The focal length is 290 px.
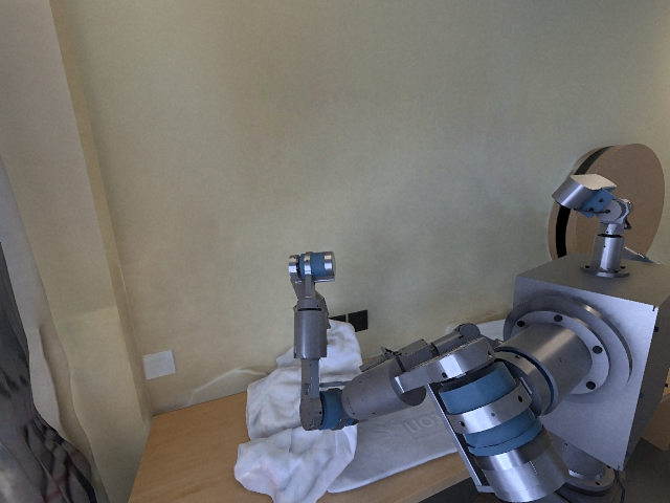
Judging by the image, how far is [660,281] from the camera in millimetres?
476

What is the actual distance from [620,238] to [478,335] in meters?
0.466

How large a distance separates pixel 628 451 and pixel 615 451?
0.025 metres

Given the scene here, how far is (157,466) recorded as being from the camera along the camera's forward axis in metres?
0.815

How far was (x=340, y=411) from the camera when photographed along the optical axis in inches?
22.40

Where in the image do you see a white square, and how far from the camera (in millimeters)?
(159, 368), 970 millimeters

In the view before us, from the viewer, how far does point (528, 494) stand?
291 mm

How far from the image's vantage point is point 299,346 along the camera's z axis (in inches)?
23.29

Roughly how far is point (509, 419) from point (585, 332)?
0.220m

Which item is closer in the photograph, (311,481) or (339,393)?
(339,393)

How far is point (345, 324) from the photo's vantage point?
39.87 inches

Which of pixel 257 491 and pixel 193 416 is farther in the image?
pixel 193 416

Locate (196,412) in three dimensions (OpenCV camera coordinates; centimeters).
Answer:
(-48.3, 56.0, 100.9)

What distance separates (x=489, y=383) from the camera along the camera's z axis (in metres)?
0.325

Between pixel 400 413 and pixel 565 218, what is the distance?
4.128 ft

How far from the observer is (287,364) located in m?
1.081

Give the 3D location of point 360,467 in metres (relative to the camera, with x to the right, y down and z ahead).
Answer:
(0.069, 0.580, 0.777)

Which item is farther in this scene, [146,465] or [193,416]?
[193,416]
